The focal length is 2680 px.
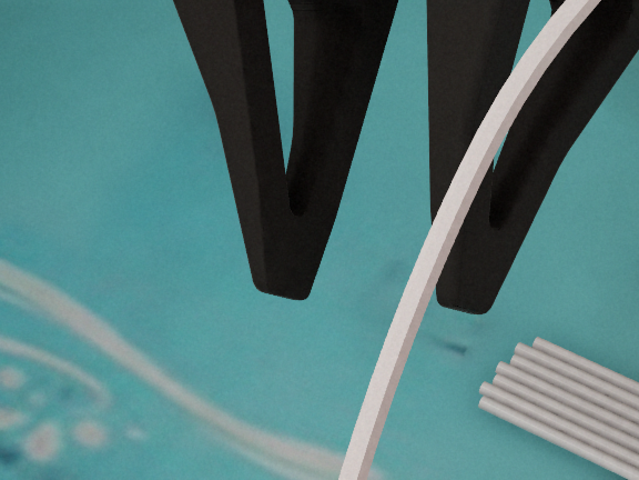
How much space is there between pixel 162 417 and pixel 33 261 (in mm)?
60

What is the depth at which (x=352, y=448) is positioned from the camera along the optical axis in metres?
0.359

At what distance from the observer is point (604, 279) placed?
0.664 meters

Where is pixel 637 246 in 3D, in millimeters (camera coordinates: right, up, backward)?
(79, -2, -671)

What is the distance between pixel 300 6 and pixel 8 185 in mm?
190

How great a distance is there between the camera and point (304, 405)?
2.095 feet

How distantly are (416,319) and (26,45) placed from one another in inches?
14.84

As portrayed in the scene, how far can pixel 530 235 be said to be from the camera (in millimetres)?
674

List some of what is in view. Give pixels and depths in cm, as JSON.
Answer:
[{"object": "white refill", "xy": [590, 380], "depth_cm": 63.9}, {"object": "white cord", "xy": [437, 248], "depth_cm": 36.0}]

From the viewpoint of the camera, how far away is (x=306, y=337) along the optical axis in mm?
652

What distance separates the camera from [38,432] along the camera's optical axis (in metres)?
0.634

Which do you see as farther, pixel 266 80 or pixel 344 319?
pixel 344 319

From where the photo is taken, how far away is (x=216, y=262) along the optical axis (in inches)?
26.32

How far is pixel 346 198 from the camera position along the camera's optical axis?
68.3cm

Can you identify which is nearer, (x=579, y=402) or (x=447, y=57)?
(x=447, y=57)

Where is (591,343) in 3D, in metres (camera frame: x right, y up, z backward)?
(0.066, -0.025, -0.651)

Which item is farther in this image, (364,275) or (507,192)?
(364,275)
